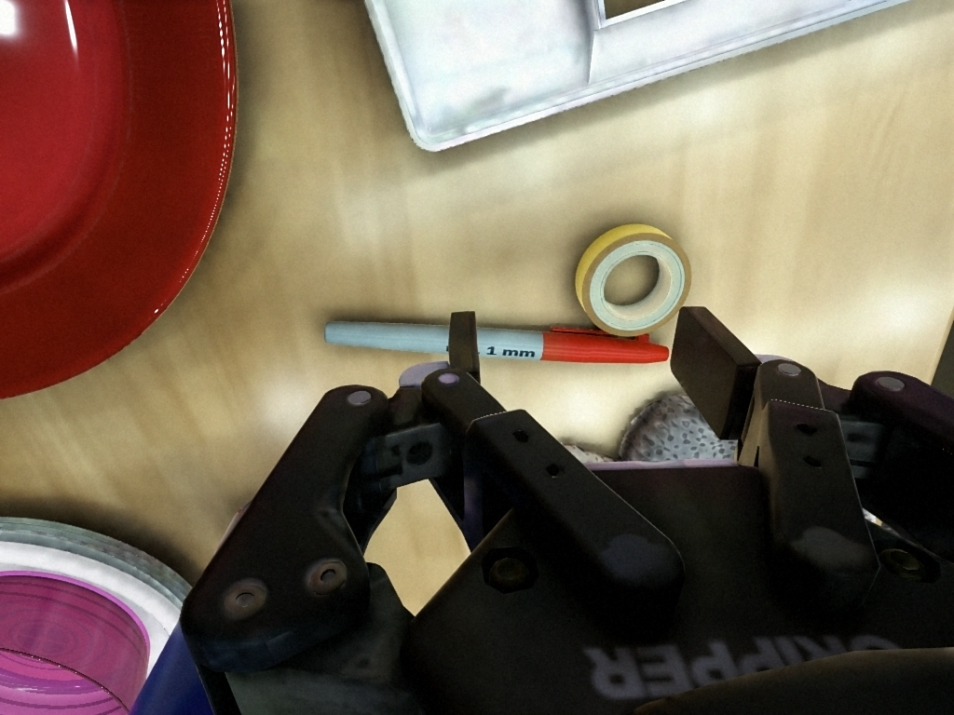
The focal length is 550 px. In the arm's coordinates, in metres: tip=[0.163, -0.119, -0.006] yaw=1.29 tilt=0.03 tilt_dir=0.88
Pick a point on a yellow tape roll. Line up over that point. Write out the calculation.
Yellow tape roll: pixel (668, 306)
Going straight down, the gripper lands at: (539, 267)
Gap right in the image ≈ 0.050 m
Gap up in the image ≈ -0.014 m
Image right, in the arm's axes = (cos(yaw), sin(yaw)) = (cos(1.29), sin(1.29)) = (0.277, 0.961)
Image up, in the arm's axes = (-sin(yaw), cos(yaw)) = (-0.961, 0.277)
Move = gap right × image right + gap up × image up = 0.050 × (0.277, 0.961) + (-0.014) × (-0.961, 0.277) = (0.027, 0.044) m
Goal = tip + move = (0.163, -0.119) + (0.027, 0.044) = (0.190, -0.075) m
Length of the move = √(0.027² + 0.044²) = 0.052 m
Lined up already (within 0.02 m)? 0.052 ≥ 0.02, so no
